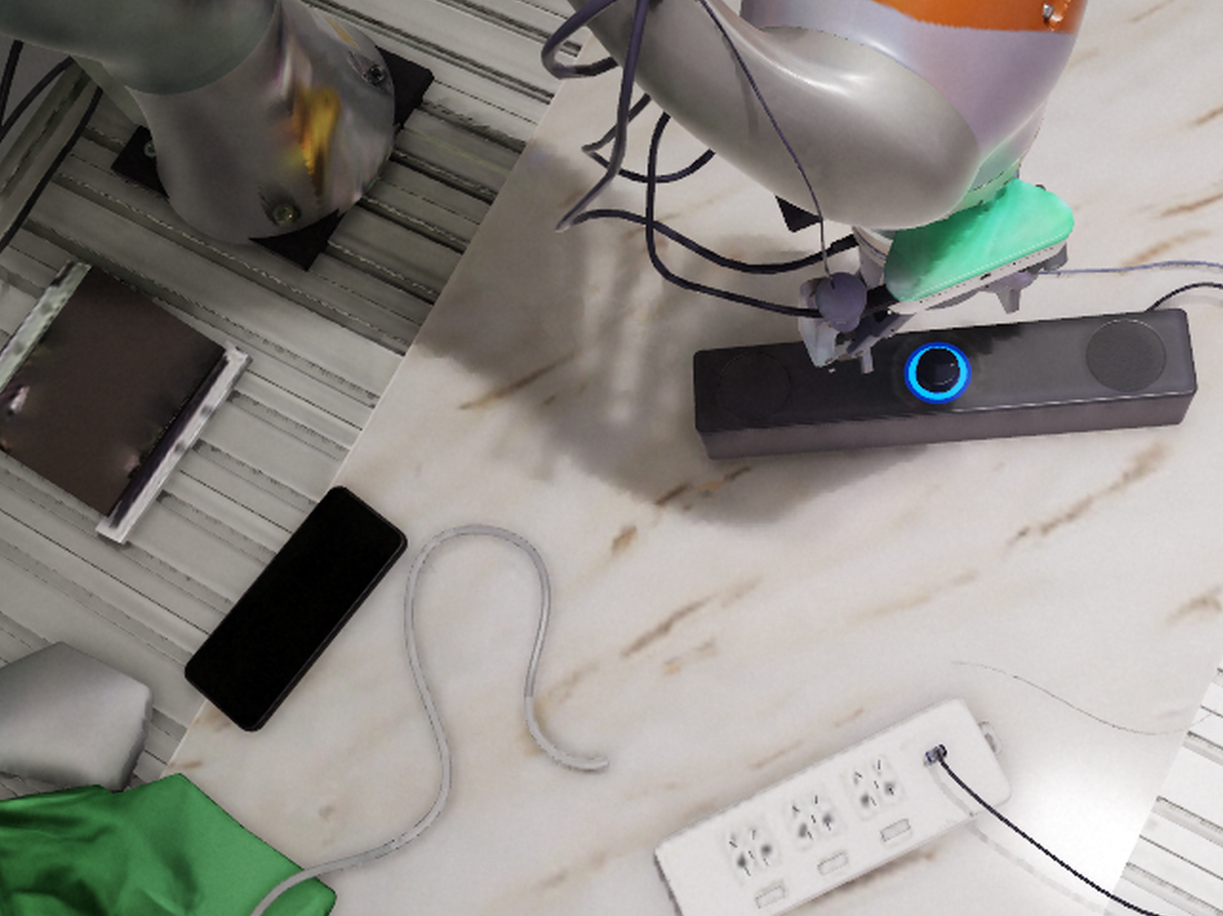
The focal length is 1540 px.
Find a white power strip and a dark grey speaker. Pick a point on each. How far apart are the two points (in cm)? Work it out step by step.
White power strip: pixel (858, 829), depth ≈ 93.4 cm
Dark grey speaker: pixel (1052, 372), depth ≈ 96.9 cm
Offset across the image ≈ 30.7 cm
Depth offset = 96.9 − 93.4 = 3.5 cm
Total distance = √(offset across the image² + depth offset²) = √(30.7² + 3.5²) = 30.9 cm
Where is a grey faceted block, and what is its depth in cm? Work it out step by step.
Pixel: (58, 736)
Edge pixels: (31, 778), (67, 643)
Size in pixels = √((67 − 31)² + (778 − 643)²) = 140 px
True size ≈ 9.5 cm
Distance = focal length × true size ÷ size in pixels = 1540 × 9.5 ÷ 140 = 104.5 cm
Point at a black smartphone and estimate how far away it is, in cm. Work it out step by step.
Pixel: (313, 570)
Edge pixels: (215, 706), (374, 510)
Size in pixels = √((374 − 215)² + (706 − 510)²) = 252 px
True size ≈ 17.2 cm
Distance = focal length × true size ÷ size in pixels = 1540 × 17.2 ÷ 252 = 105.1 cm
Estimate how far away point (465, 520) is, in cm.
107.6
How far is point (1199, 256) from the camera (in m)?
1.04
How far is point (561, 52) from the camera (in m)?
1.19
